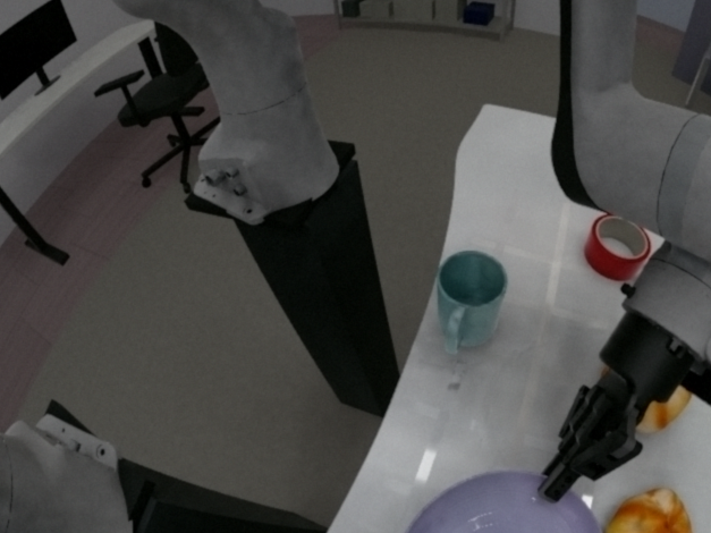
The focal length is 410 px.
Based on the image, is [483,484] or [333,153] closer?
[483,484]

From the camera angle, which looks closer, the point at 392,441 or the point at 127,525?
the point at 127,525

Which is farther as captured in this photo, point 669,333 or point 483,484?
point 483,484

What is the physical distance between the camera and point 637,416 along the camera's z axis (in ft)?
0.765

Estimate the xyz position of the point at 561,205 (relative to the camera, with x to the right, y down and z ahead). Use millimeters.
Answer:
(331, -106, 598)

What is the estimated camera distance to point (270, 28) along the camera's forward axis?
36.0cm

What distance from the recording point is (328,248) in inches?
22.68

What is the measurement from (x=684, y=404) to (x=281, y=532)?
0.671 meters

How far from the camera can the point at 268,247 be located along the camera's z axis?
1.974 ft

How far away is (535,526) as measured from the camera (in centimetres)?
28.4

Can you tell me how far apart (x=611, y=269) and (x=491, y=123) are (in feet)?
1.378

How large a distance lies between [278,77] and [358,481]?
0.441 meters

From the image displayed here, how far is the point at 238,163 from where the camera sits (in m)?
0.476

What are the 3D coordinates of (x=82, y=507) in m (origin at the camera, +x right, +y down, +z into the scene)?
(-0.257, 0.197, 0.263)

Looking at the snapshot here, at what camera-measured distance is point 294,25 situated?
0.392 m

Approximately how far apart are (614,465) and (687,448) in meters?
0.239

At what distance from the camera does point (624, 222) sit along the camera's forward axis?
50.8 cm
